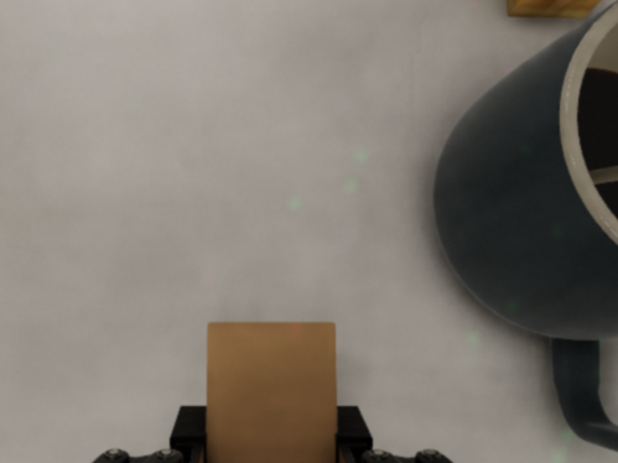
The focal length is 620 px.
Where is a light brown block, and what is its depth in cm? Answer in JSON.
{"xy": [253, 381], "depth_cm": 13.6}
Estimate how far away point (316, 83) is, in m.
0.228
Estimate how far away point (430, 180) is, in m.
0.223
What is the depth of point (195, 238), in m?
0.220
